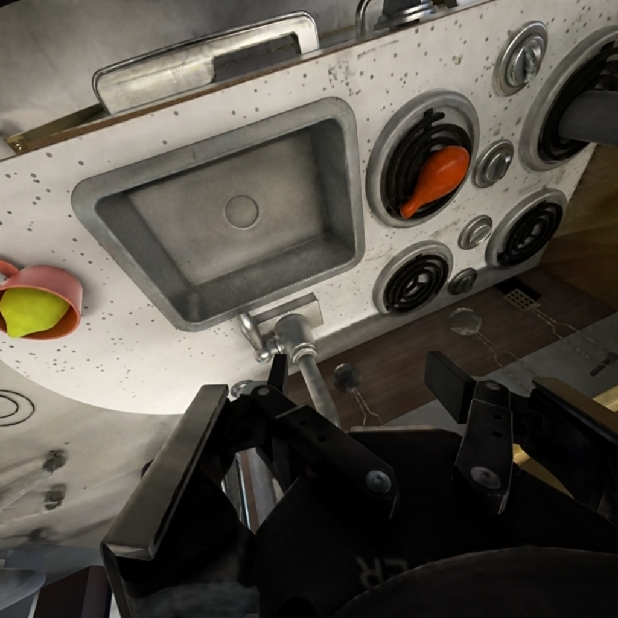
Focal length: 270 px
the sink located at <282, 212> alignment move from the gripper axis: left by 5.9 cm / up by 9.7 cm
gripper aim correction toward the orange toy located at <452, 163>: right by 11.2 cm / up by 13.7 cm
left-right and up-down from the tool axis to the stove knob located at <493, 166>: right by 19.3 cm / up by 14.8 cm
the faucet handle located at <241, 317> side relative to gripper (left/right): left
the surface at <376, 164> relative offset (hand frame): right by 4.2 cm / up by 13.8 cm / forward by 14.6 cm
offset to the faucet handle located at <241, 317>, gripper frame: left by 10.3 cm / down by 2.1 cm / forward by 14.7 cm
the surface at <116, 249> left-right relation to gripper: left
